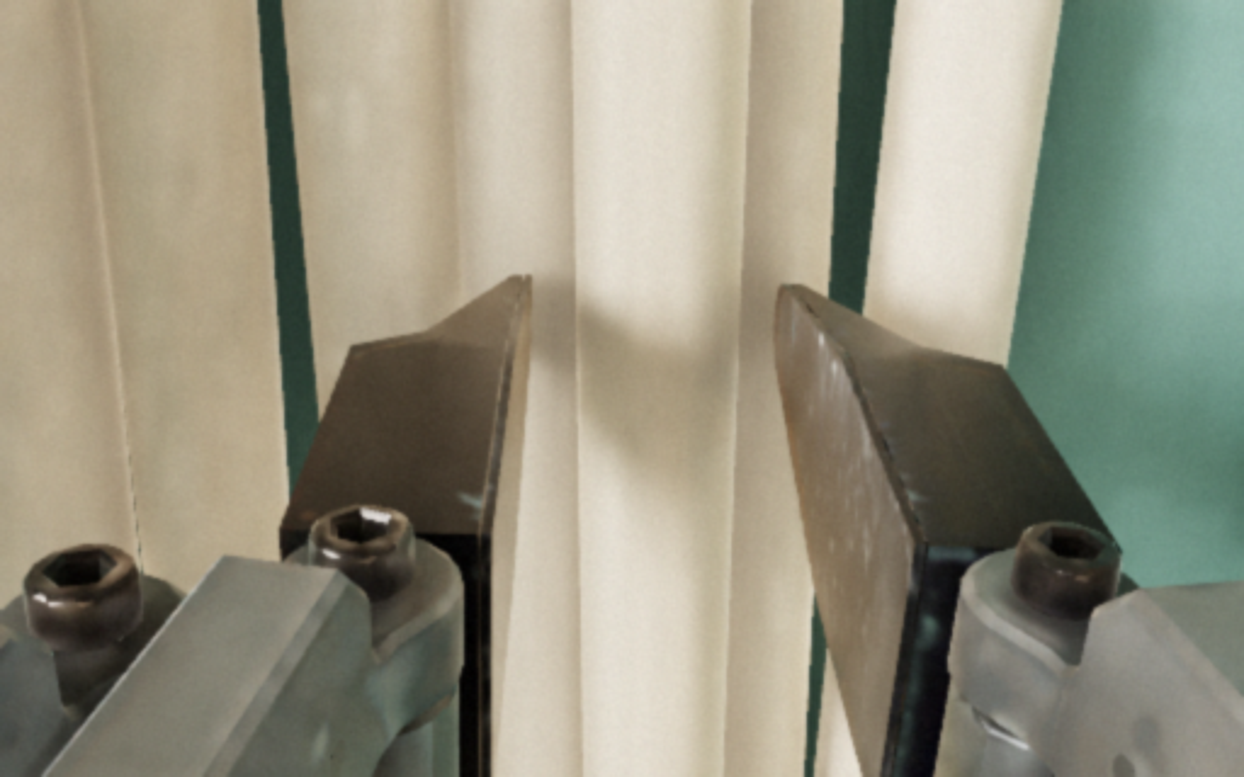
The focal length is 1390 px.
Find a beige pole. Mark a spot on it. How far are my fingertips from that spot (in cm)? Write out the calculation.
Where the fingertips would meet: at (653, 307), depth: about 13.7 cm
Beige pole: at (674, 423), depth: about 13.1 cm
Ahead = object depth - fingertip depth = 13.1 - 13.7 = -0.6 cm
Right of the fingertips: about 0.2 cm
Down from the fingertips: about 1.1 cm
Distance = sqrt(ahead^2 + right^2 + down^2) = sqrt((-0.6)^2 + 0.2^2 + 1.1^2) = 1.3 cm
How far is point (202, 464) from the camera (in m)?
0.139
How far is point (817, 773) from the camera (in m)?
0.173
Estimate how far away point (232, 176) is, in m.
0.130
